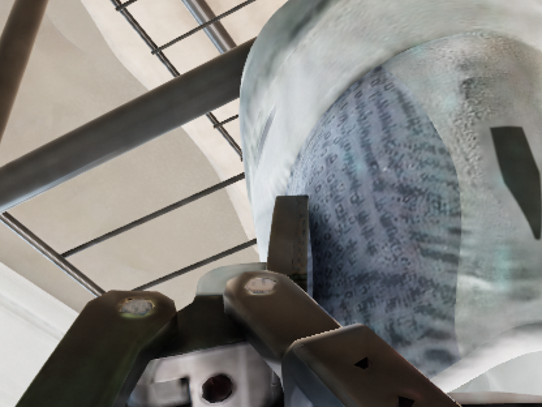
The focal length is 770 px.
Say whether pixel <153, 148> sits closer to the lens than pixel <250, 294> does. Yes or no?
no
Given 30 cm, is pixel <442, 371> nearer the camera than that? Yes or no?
yes
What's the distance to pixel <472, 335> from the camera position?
12.1 cm
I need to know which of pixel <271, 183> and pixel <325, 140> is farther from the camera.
pixel <271, 183>
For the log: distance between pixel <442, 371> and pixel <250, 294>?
3.4 cm
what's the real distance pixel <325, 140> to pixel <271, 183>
3.3 cm
